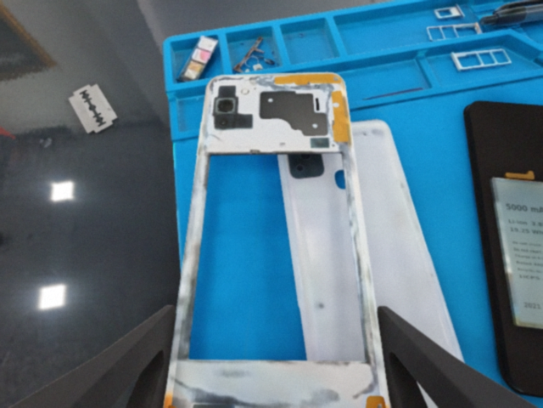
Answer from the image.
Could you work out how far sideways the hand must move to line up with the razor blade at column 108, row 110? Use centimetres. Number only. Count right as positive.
-11.7

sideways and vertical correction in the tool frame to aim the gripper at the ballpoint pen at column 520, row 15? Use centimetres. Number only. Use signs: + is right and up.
[17.1, 12.2]

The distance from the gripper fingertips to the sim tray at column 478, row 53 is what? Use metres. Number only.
0.229

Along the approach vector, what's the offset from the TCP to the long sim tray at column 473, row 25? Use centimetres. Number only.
17.0

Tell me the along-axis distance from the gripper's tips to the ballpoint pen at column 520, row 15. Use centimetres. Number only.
16.2

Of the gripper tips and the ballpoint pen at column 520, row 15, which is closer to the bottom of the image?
the gripper tips

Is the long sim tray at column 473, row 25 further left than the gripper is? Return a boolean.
false

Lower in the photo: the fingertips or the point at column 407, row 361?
the point at column 407, row 361

